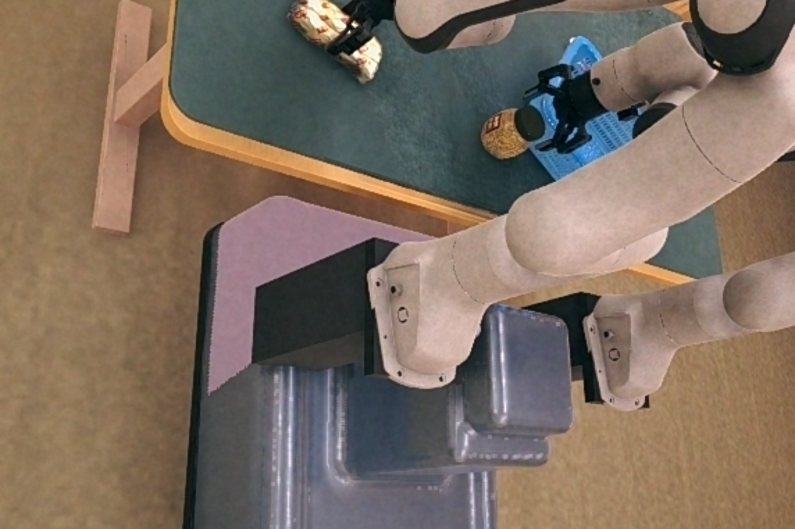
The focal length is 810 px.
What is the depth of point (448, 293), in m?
1.11
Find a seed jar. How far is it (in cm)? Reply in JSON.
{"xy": [503, 135], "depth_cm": 141.3}
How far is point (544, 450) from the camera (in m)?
1.42
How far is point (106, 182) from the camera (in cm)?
171.1
